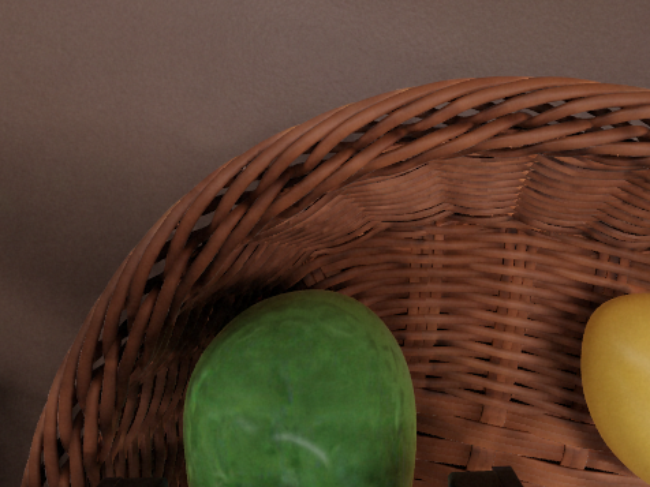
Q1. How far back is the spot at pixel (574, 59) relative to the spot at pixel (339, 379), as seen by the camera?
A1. 6.6cm

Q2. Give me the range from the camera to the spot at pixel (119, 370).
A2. 15.7cm

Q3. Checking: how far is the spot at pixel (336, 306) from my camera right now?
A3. 17.6cm

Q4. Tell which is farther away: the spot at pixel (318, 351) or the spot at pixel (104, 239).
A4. The spot at pixel (104, 239)

